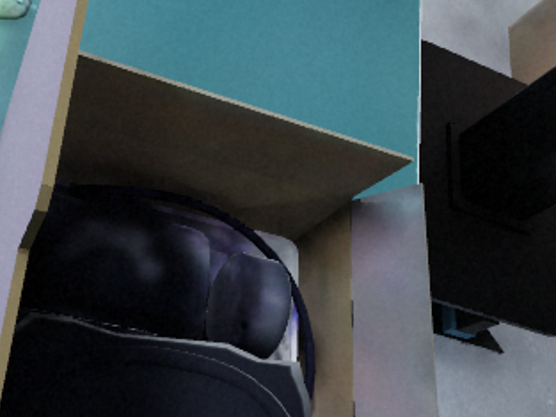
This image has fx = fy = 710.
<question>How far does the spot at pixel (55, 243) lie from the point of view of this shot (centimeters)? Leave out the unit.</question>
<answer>30.6</answer>
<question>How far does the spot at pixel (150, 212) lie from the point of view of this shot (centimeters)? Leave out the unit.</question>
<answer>34.9</answer>
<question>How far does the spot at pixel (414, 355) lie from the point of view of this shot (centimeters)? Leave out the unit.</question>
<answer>30.3</answer>
